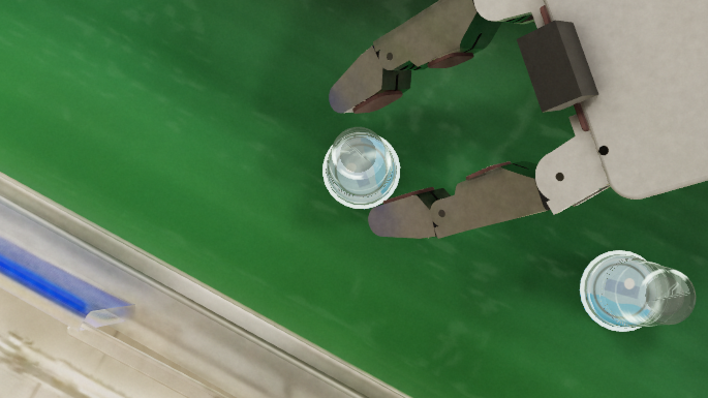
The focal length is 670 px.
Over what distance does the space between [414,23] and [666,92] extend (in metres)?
0.153

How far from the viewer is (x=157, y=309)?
51.2cm

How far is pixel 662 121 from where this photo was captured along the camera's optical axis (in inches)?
12.96

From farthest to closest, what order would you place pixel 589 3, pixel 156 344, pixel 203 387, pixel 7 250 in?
pixel 156 344, pixel 7 250, pixel 203 387, pixel 589 3

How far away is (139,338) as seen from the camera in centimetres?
50.8

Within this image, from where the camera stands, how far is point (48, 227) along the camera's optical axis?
1.719ft

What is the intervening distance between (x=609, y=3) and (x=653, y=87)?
0.048 metres

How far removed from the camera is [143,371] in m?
0.435

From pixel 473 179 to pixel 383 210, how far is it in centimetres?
7.3

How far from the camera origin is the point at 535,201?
38.0 centimetres

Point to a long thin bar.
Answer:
[194, 392]

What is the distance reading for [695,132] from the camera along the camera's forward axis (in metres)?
0.321

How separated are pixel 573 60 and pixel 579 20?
0.092 feet

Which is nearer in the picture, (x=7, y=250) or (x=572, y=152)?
(x=572, y=152)

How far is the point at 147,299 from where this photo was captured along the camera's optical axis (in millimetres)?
513

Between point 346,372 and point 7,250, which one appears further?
point 346,372

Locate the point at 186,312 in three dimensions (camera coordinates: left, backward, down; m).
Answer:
(0.127, -0.511, 0.086)

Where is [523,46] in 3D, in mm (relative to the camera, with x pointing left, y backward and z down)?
(-87, -344, -78)

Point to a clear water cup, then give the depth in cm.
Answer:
(372, 176), 46.0 cm
